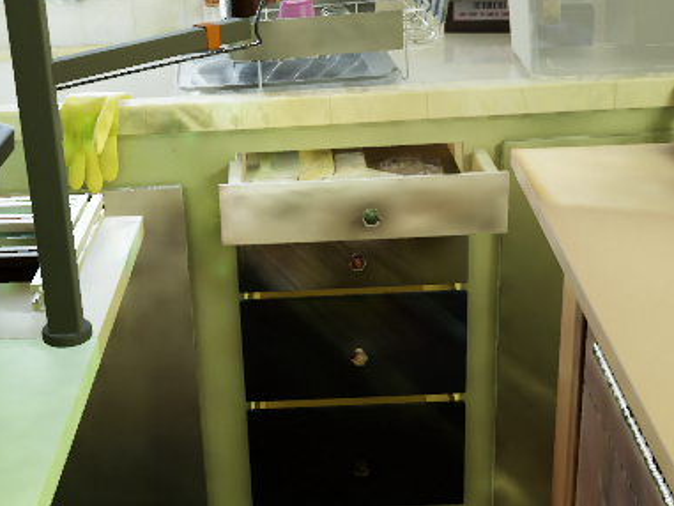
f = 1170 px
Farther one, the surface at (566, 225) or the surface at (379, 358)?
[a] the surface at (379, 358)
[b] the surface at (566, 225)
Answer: a
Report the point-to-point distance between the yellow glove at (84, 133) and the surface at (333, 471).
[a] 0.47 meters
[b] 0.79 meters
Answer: b
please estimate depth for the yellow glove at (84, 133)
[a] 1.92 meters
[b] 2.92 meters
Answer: a
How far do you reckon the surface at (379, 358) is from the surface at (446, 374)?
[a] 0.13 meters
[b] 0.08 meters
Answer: a
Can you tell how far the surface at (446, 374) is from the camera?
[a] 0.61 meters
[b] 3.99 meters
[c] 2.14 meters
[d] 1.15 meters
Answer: c
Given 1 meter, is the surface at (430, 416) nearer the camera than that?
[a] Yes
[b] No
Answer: b
